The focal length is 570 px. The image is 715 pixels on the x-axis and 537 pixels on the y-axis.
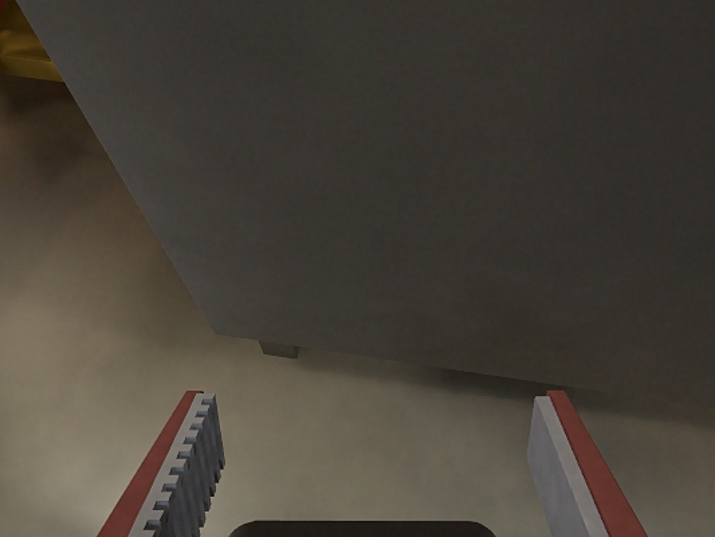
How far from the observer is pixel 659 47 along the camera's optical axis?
0.204m

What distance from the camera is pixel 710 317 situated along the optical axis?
0.372m

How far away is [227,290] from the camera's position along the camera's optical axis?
18.18 inches

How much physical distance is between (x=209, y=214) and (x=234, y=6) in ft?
0.529

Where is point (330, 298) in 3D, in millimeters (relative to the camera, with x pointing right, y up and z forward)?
(-21, -23, 443)

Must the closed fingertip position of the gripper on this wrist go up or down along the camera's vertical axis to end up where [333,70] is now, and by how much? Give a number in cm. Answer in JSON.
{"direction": "up", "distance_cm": 11.9}

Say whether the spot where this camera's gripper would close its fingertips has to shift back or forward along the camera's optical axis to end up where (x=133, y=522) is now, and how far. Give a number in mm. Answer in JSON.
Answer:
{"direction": "back", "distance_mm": 34}

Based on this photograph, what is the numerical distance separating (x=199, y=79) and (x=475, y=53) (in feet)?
0.404

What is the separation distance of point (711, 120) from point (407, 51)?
0.420 feet

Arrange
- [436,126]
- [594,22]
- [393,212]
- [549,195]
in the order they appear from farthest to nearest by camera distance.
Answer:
[393,212]
[549,195]
[436,126]
[594,22]

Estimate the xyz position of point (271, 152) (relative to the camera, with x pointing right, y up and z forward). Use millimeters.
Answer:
(-44, 60, 296)

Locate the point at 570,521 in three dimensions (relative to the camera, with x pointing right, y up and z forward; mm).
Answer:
(38, -45, 100)

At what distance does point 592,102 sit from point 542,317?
0.697 ft

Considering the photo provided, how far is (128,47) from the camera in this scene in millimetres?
250

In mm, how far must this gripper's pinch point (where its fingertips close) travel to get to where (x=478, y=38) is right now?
155

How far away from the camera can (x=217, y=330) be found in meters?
0.549

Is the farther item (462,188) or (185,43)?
(462,188)

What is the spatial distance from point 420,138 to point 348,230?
0.320 ft

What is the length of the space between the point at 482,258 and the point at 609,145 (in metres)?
0.119

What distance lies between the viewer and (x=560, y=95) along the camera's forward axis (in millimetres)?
231

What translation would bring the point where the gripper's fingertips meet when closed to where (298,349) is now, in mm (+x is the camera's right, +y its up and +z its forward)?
(-73, -59, 544)

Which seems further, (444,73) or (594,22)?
(444,73)

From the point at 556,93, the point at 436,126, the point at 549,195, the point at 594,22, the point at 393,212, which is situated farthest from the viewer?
the point at 393,212

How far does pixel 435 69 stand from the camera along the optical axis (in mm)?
231

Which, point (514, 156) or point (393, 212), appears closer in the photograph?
point (514, 156)

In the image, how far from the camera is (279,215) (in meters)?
0.349

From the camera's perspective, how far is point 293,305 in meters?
0.467
